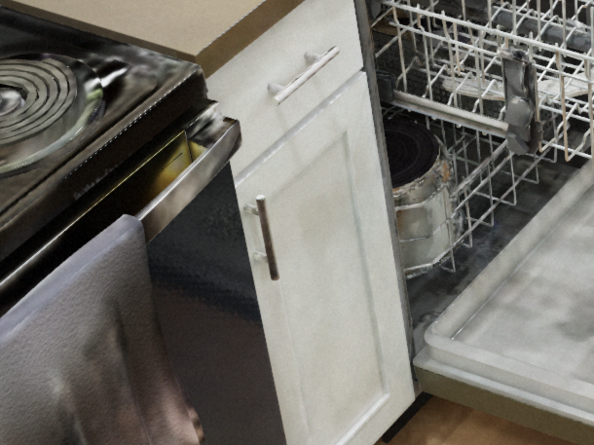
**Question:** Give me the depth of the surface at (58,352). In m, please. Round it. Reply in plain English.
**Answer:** The distance between the lens and the surface at (58,352) is 2.1m.

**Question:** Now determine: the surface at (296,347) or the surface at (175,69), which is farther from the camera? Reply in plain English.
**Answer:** Between the surface at (175,69) and the surface at (296,347), the one that lies farther from the camera is the surface at (296,347).

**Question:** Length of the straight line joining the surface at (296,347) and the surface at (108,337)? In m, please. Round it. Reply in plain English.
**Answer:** Measured in 3D, the distance from the surface at (296,347) to the surface at (108,337) is 0.6m.

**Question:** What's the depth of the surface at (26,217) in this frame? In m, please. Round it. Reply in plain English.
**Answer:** In this image, the depth of the surface at (26,217) is roughly 2.2m.

